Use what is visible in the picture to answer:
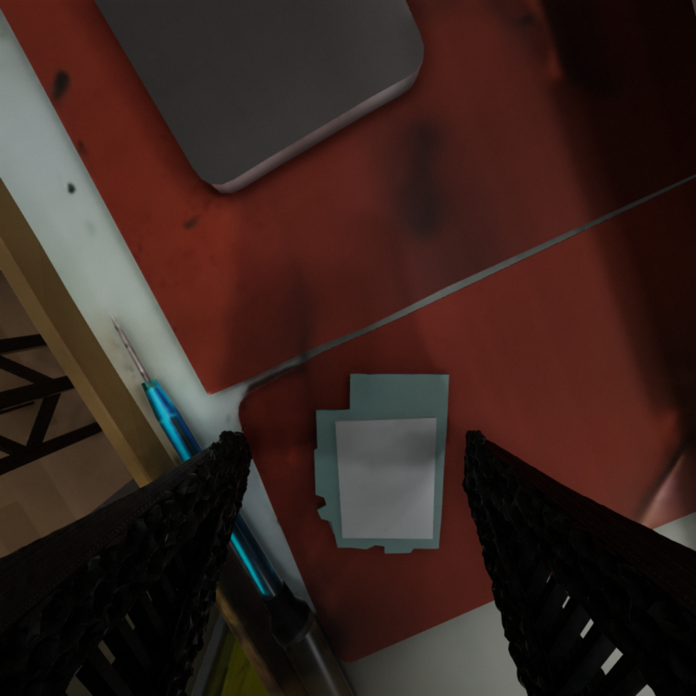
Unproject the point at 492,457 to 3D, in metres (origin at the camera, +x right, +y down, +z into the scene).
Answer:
(0.038, 0.029, 0.080)

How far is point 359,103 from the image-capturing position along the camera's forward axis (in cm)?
8.5

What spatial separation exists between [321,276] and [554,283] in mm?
79

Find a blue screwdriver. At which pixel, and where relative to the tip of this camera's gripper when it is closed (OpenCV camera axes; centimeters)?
[290,611], offset (-2.3, 6.2, 1.0)

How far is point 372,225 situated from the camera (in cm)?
9.7

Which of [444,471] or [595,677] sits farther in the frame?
[444,471]

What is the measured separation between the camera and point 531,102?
93 millimetres

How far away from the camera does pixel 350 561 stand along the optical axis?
113mm

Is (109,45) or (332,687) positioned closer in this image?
(109,45)

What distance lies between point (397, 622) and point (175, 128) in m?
0.19

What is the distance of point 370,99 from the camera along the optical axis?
0.09 meters

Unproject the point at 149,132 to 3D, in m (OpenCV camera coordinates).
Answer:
(-0.062, -0.067, 0.093)

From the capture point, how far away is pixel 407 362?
0.340 ft

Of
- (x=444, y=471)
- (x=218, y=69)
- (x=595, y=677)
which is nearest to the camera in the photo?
(x=595, y=677)

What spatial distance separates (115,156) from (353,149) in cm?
7.4

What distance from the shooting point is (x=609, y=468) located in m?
0.11

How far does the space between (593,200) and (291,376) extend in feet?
0.38

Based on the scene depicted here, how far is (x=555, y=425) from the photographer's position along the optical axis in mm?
107
